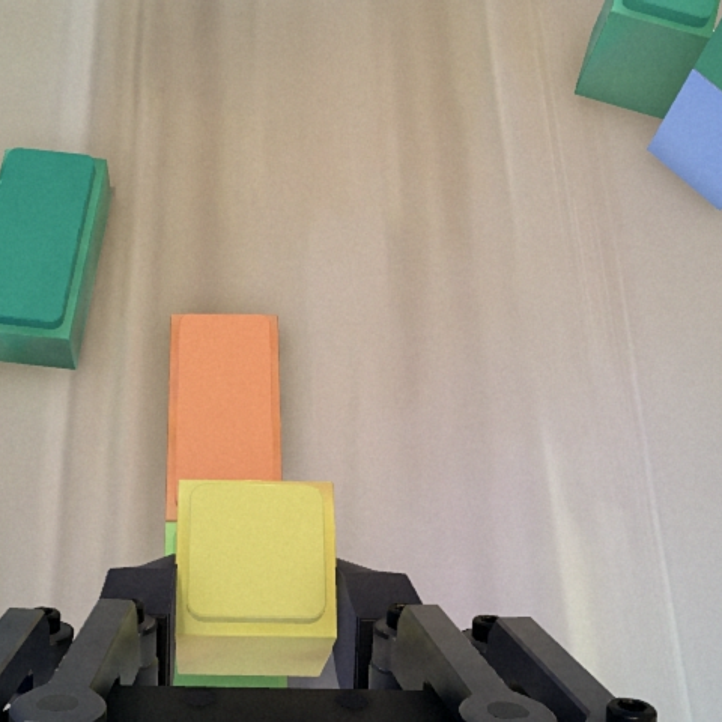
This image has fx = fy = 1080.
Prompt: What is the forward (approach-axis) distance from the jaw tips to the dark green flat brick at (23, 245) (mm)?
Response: The dark green flat brick at (23, 245) is 83mm ahead.

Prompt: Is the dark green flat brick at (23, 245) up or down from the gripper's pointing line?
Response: In gripper coordinates, pointing straight at the dark green flat brick at (23, 245) requires the gripper to move up.

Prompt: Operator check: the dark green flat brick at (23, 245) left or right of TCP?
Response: The answer is left.

